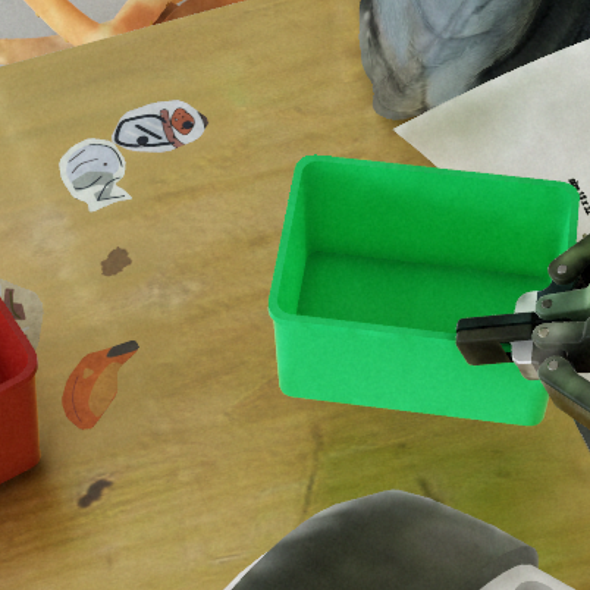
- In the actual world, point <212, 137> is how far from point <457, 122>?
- 17.4cm
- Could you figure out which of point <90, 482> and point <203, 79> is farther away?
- Point <203, 79>
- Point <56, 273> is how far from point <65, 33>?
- 75.2cm
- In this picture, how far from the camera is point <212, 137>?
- 112.2cm
